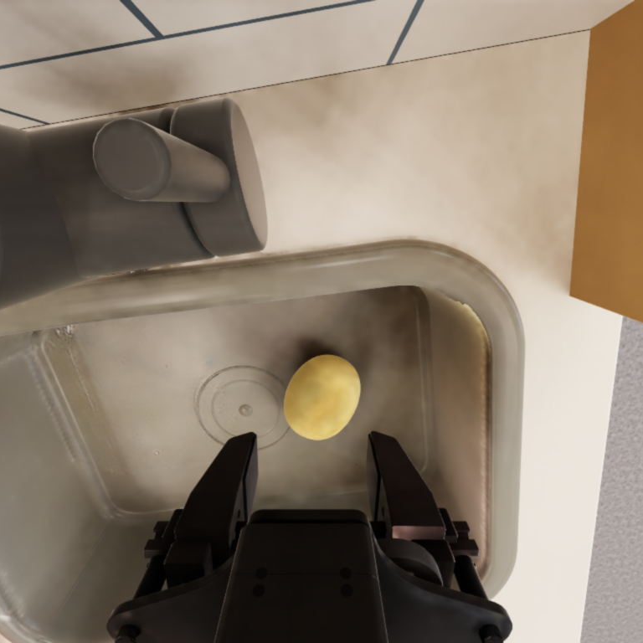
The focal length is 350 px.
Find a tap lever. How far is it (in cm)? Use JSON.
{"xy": [141, 160], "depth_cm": 3.4}
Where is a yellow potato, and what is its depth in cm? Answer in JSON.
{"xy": [322, 393], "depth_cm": 16.6}
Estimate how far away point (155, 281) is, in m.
0.111
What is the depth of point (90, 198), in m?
0.059
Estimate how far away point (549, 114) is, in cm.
10.2
